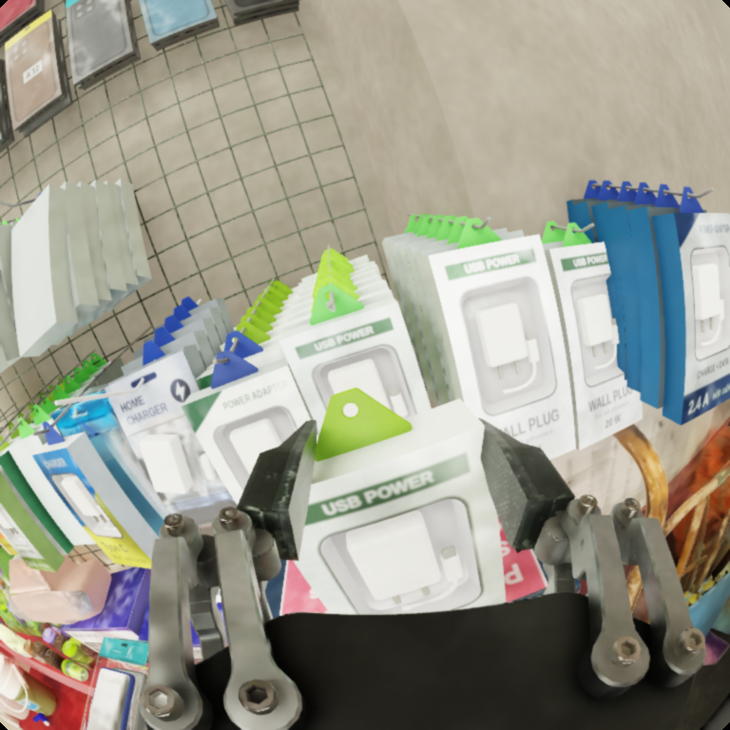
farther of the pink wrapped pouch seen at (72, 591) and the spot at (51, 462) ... The pink wrapped pouch seen at (72, 591).
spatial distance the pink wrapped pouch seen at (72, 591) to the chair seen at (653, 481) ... 814 mm.
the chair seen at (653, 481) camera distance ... 301 mm.
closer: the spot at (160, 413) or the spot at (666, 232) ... The spot at (666, 232).
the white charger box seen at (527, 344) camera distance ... 265 mm.
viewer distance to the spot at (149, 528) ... 292 mm.
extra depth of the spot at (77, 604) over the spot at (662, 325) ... 93 mm.
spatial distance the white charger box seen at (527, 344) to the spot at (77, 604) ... 690 mm.
